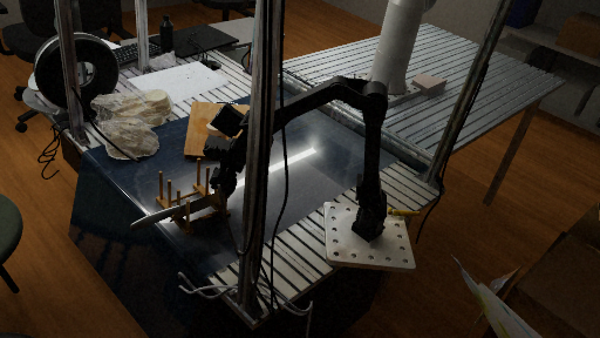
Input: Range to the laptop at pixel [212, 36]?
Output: Looks like 2.22 m.
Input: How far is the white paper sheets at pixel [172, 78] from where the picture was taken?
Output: 1.86 m, roughly.
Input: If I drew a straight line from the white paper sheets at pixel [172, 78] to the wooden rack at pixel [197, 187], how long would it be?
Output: Roughly 0.69 m.
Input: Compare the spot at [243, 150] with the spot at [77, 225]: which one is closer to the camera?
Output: Pretty sure it's the spot at [243, 150].
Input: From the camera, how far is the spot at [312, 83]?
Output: 1.87 m.
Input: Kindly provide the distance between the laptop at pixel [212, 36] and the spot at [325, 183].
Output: The distance is about 1.11 m.
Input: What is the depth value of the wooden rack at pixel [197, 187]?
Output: The depth is 1.33 m.
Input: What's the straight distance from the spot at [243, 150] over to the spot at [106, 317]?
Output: The distance is about 1.08 m.
